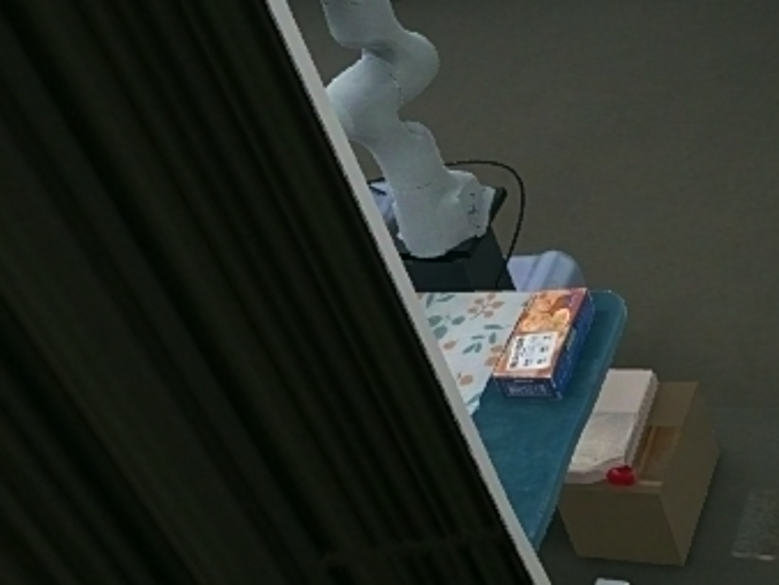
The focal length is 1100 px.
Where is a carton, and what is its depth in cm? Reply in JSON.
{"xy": [681, 487], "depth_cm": 219.1}
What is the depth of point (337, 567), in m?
1.125
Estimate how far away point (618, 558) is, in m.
2.258
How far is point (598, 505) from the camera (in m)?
2.182
